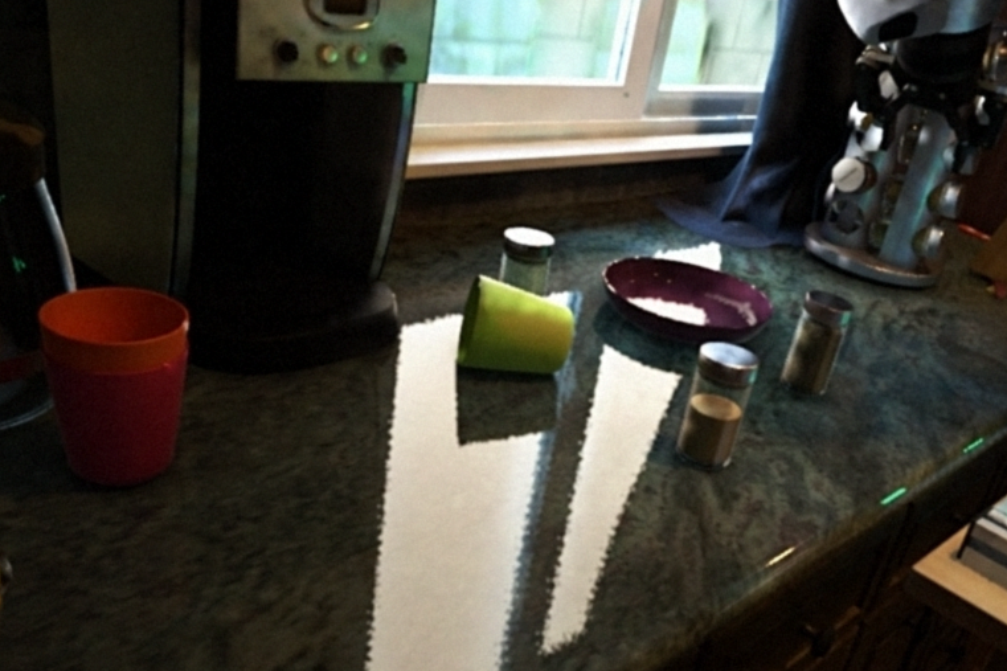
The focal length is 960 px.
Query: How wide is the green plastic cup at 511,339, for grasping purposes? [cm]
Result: 6.7 centimeters
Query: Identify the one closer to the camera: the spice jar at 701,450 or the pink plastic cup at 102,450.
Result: The pink plastic cup
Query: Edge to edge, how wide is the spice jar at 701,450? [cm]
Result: 4.4 centimeters
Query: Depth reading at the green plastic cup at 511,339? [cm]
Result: 78.2 centimeters
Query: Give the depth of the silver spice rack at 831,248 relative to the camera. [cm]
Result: 126.6 centimeters
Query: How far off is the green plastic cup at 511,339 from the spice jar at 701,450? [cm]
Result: 18.2 centimeters
